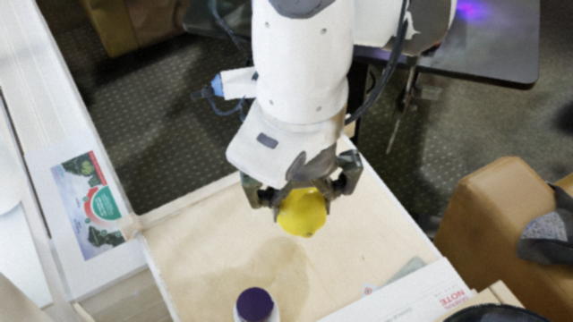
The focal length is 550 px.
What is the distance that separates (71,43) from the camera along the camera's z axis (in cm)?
200.2

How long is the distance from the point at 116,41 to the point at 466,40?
4.149 ft

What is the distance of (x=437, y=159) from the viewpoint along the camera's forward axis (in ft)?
5.48

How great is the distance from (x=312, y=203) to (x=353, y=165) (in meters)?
0.08

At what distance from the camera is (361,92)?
1.07 meters

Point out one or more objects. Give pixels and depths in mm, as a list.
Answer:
- grey card (415, 260): 719 mm

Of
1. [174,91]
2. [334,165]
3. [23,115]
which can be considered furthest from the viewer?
[174,91]

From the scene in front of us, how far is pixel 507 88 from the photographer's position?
184.1 cm

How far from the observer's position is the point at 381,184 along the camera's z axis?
2.614 ft

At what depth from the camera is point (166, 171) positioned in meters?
1.66

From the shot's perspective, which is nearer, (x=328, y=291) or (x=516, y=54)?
(x=328, y=291)

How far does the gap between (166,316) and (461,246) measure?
1.756ft

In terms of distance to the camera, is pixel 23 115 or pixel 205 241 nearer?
pixel 205 241

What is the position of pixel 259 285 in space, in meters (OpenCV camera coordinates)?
(-0.036, 0.162, 0.709)

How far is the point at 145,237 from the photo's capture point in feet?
2.48

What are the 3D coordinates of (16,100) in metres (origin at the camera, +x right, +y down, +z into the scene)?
(-0.509, -0.114, 1.027)

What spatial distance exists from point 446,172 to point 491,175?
0.86 m

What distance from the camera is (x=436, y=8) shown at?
1.549ft
